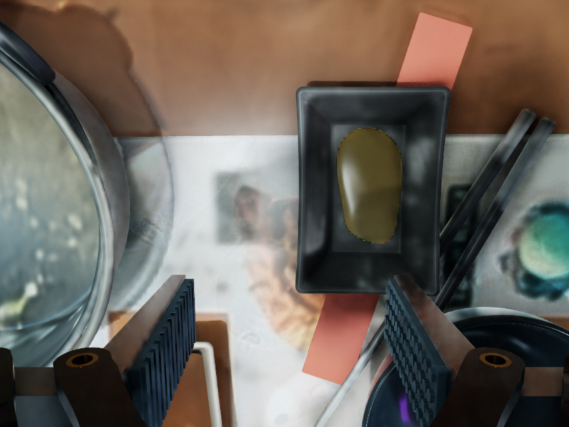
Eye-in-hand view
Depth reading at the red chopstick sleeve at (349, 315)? 10.7 inches
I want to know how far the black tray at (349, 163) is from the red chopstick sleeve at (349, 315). 3.2 inches
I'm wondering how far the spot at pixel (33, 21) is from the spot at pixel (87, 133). 3.9 inches
